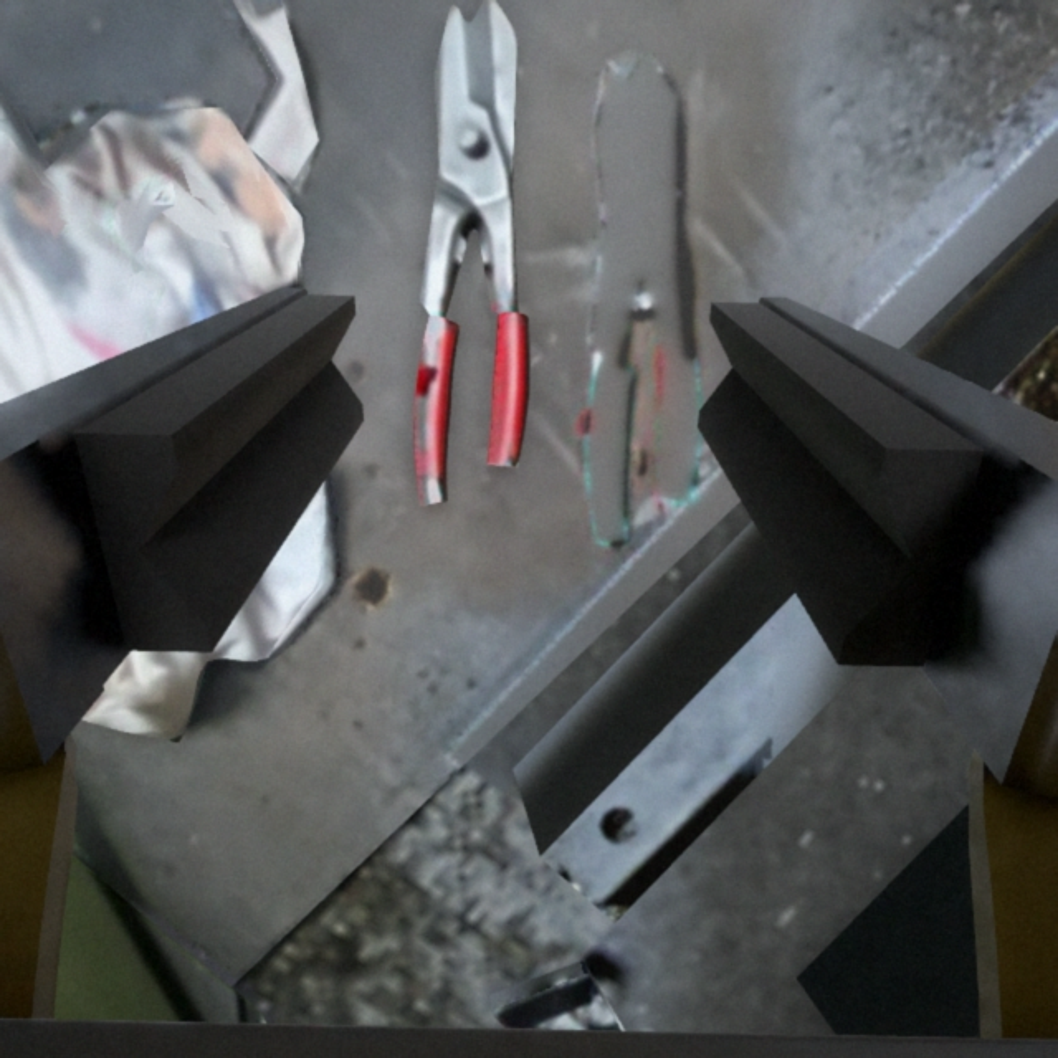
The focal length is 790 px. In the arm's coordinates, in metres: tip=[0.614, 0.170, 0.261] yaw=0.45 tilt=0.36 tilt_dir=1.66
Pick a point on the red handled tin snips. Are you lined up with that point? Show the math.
Red handled tin snips: pixel (468, 88)
Going straight down, the gripper lands at: (466, 408)
Error right in the image ~ -0.001 m
Error up in the image ~ 0.128 m
Image right, in the arm's axes = (cos(yaw), sin(yaw)) = (cos(0.45), sin(0.45)) = (0.900, 0.435)
Image up, in the arm's axes = (-sin(yaw), cos(yaw)) = (-0.435, 0.900)
Move = error right * image right + error up * image up = -0.001 * (0.900, 0.435) + 0.128 * (-0.435, 0.900) = (-0.057, 0.115) m
Target = tip + move = (0.614, 0.170) + (-0.057, 0.115) = (0.557, 0.285) m
Length of the move = sqrt((-0.057)**2 + 0.115**2) = 0.128 m
Lined up (within 0.02 m)? 0.128 >= 0.02, so no
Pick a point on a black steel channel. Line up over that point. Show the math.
Black steel channel: pixel (582, 800)
Going straight down, the gripper lands at: (466, 408)
Error right in the image ~ 0.041 m
Error up in the image ~ -0.149 m
Image right, in the arm's axes = (cos(yaw), sin(yaw)) = (cos(0.45), sin(0.45)) = (0.900, 0.435)
Image up, in the arm's axes = (-sin(yaw), cos(yaw)) = (-0.435, 0.900)
Move = error right * image right + error up * image up = 0.041 * (0.900, 0.435) + (-0.149) * (-0.435, 0.900) = (0.102, -0.116) m
Target = tip + move = (0.614, 0.170) + (0.102, -0.116) = (0.716, 0.054) m
Length of the move = sqrt(0.102**2 + (-0.116)**2) = 0.154 m
Lined up before moving (within 0.02 m)? 0.154 >= 0.02, so no
